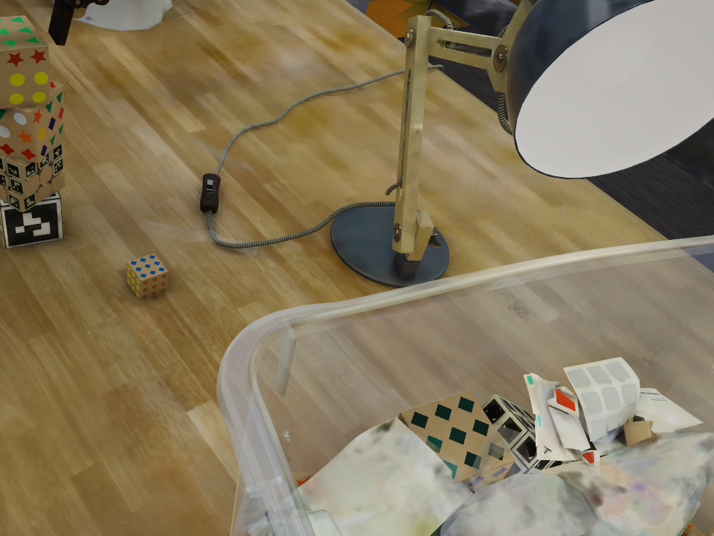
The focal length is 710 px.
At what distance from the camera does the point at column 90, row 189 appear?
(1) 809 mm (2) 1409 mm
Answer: (1) 809 mm
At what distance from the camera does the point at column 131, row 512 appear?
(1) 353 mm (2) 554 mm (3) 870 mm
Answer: (2) 554 mm
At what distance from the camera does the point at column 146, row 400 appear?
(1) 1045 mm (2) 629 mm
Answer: (2) 629 mm
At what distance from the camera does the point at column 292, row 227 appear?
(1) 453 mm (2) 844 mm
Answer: (2) 844 mm
